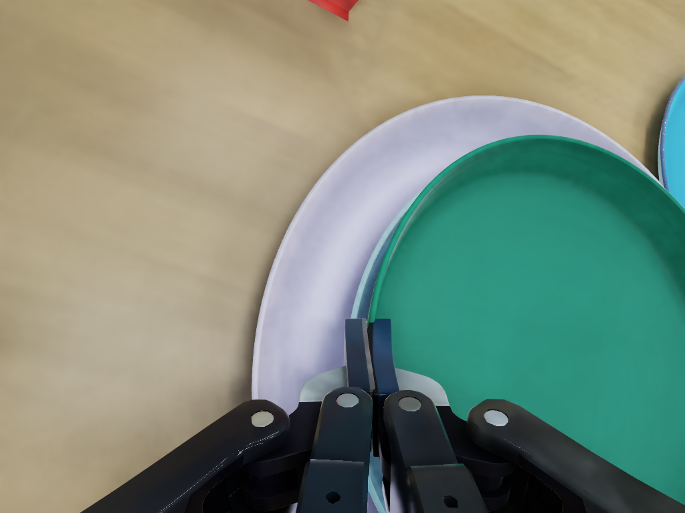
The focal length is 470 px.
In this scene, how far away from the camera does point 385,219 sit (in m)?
0.203

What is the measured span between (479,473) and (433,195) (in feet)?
0.339

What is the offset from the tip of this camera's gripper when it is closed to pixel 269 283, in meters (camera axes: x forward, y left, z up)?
(0.006, 0.033, 0.021)

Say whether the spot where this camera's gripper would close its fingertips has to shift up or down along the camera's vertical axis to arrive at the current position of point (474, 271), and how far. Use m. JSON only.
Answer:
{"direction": "up", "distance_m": 0.024}

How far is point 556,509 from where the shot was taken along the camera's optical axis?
0.327ft

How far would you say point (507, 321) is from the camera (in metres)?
0.188

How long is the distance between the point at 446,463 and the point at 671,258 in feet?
0.623

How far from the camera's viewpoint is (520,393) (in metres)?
0.183

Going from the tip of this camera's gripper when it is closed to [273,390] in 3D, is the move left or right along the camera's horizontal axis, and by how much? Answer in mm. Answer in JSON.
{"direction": "left", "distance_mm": 33}

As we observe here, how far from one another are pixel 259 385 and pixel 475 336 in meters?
0.084

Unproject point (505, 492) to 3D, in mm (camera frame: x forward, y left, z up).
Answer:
(106, -36, -53)

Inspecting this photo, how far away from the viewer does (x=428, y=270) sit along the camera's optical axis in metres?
0.181

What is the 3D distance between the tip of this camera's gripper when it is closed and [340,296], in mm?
37

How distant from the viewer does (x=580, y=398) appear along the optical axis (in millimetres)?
192

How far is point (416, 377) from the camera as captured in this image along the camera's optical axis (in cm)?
12.7

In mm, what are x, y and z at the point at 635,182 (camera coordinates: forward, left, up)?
(210, -130, 33)

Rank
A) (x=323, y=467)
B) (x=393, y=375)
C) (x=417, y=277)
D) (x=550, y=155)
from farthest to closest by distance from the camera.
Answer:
(x=550, y=155) > (x=417, y=277) > (x=393, y=375) > (x=323, y=467)

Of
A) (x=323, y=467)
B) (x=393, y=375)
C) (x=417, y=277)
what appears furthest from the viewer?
(x=417, y=277)

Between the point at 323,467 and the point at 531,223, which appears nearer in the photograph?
the point at 323,467

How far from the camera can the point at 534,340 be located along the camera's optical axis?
0.190 metres

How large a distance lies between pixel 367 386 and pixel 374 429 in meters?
0.012

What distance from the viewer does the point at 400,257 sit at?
0.584ft

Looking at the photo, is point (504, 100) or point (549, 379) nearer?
point (549, 379)

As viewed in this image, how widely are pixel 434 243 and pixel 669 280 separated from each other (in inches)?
4.97

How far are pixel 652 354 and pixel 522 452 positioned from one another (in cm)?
15.4

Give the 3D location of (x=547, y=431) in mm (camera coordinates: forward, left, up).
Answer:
(100, -43, -37)

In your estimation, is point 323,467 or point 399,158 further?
point 399,158
